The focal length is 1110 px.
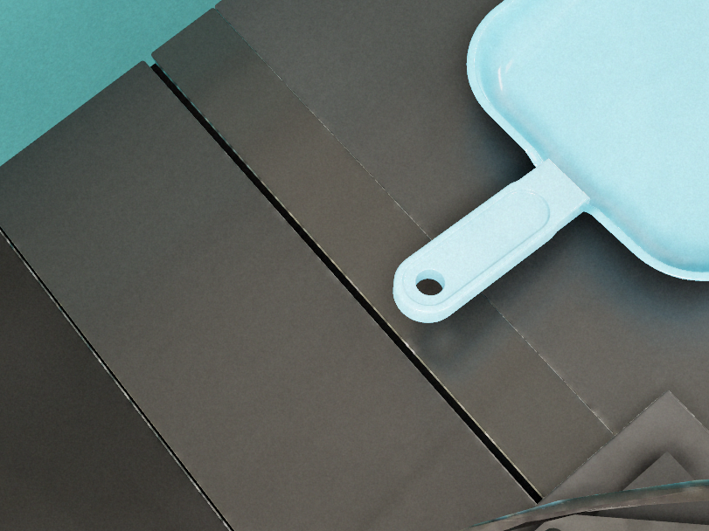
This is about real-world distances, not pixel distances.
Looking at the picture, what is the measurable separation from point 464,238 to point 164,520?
0.503ft

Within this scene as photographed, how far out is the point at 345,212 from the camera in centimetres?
45.0

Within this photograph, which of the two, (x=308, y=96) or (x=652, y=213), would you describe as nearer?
(x=652, y=213)

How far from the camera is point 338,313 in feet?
1.427

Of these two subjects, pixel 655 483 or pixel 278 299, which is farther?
pixel 278 299

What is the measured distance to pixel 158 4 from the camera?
0.663m

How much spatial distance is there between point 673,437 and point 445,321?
0.316ft

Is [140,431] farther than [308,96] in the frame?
No

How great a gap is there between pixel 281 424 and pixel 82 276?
0.105m

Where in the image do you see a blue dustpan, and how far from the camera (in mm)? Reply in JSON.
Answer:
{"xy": [629, 35], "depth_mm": 448}

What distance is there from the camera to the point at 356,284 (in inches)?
17.25

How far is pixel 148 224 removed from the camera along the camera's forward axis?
46.1 cm

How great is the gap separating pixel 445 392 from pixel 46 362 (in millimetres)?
158

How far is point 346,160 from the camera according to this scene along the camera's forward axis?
1.503 ft

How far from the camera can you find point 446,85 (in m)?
0.464

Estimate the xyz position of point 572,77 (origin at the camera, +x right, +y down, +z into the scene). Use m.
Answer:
(0.088, -0.076, 0.445)

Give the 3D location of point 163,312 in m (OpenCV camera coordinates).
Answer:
(-0.076, 0.019, 0.446)

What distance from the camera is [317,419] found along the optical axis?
42.1cm
